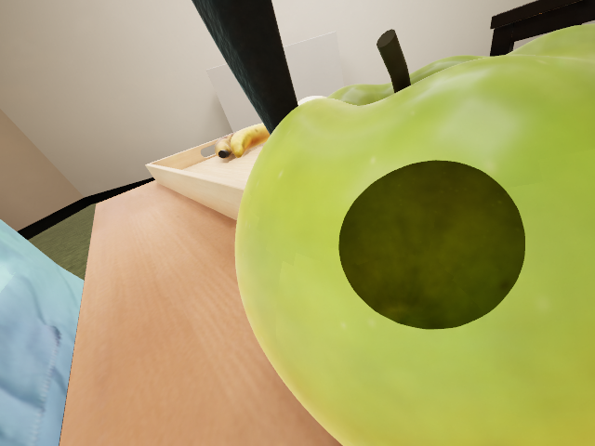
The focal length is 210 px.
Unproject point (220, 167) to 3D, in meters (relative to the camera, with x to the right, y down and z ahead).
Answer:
(-0.122, -0.091, 0.358)

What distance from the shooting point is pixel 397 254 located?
87 millimetres

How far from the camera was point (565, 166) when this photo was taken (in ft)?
0.036

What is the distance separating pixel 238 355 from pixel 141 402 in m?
0.036

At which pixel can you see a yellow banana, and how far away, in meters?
(257, 132), 0.428 meters

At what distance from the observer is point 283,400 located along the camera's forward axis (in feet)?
0.216

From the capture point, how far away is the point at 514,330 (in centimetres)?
1.2

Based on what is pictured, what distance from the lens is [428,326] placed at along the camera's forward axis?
67 millimetres

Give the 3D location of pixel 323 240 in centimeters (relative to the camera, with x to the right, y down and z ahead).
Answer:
(0.3, 0.2, 1.9)

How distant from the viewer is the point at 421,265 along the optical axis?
81 mm

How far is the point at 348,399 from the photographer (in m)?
0.019

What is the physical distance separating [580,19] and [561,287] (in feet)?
1.655

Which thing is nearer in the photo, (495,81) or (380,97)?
(495,81)

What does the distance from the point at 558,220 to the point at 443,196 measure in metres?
0.074

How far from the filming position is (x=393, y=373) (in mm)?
15

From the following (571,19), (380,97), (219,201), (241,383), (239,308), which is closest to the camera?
(380,97)

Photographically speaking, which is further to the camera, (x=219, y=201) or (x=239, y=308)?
(x=219, y=201)

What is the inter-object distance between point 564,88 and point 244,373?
3.81 inches
